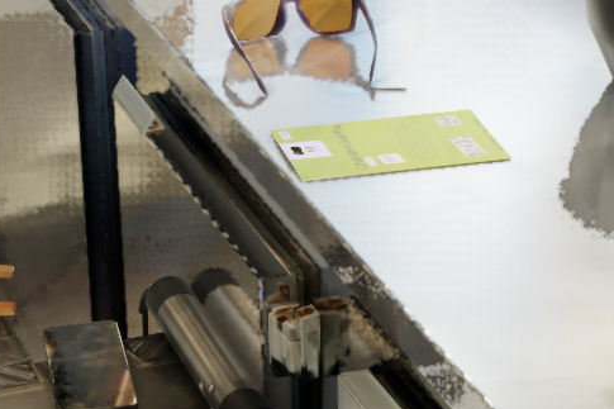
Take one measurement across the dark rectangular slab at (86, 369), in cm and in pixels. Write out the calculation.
Physical span ≈ 7.7 cm
Edges: (49, 377), (127, 362)
Span in pixels = √((127 - 49)² + (377 - 362)²) = 79 px
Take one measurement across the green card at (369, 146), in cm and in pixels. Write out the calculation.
Physical span ≈ 19.3 cm
Edges: (286, 155), (491, 134)
Span in pixels = √((491 - 286)² + (155 - 134)²) = 206 px
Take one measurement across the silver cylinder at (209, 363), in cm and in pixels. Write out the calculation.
Physical span ≈ 4.4 cm
Edges: (192, 376), (230, 348)
Span in pixels = √((230 - 192)² + (376 - 348)²) = 47 px
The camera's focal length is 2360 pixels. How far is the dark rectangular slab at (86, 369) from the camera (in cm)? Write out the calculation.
Depth = focal length × physical span / span in pixels = 2360 × 7.7 / 79 = 230.0 cm
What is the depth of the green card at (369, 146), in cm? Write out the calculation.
Depth = focal length × physical span / span in pixels = 2360 × 19.3 / 206 = 221.1 cm
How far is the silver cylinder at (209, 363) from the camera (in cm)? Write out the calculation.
Depth = focal length × physical span / span in pixels = 2360 × 4.4 / 47 = 220.9 cm
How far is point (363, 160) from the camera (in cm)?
207.7
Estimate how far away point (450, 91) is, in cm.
222.2
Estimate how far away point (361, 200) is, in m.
2.01
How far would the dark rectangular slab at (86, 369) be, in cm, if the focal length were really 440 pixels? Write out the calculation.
Depth = focal length × physical span / span in pixels = 440 × 7.7 / 79 = 42.9 cm
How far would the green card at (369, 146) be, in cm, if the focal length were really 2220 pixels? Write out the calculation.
Depth = focal length × physical span / span in pixels = 2220 × 19.3 / 206 = 208.0 cm
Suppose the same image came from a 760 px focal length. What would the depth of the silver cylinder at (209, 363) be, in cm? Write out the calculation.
Depth = focal length × physical span / span in pixels = 760 × 4.4 / 47 = 71.1 cm
